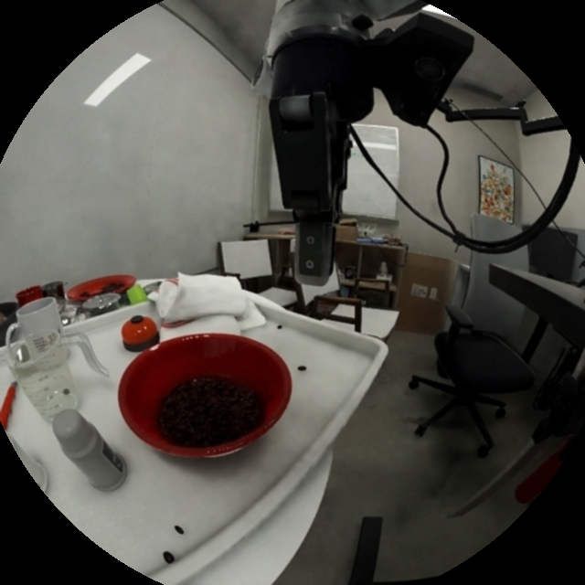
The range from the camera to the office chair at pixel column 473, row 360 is 69.7 centimetres.
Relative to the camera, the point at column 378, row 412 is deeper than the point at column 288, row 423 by 82.4 centimetres.
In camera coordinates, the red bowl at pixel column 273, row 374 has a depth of 20.7 centimetres.
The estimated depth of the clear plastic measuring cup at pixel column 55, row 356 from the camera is 11.9 centimetres.
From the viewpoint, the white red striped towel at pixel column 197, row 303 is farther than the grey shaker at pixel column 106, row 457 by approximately 28.5 centimetres.
